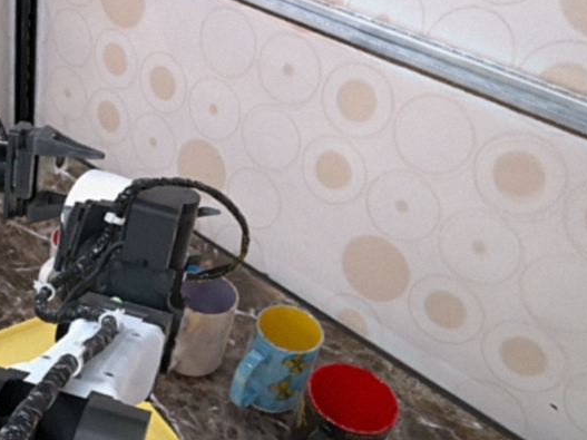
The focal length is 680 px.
- the large black mug @ (348, 434) camera depth (cm): 74.9
- the large black mug @ (348, 434) to the blue mug @ (273, 387) dist (cm): 13.0
- distance from camera to the surface at (535, 96) (cm): 81.5
- range to the blue mug @ (273, 387) (cm): 84.6
- the surface at (407, 185) z distance from camera (cm): 97.2
- sensor-to-surface at (423, 132) distance (cm): 93.1
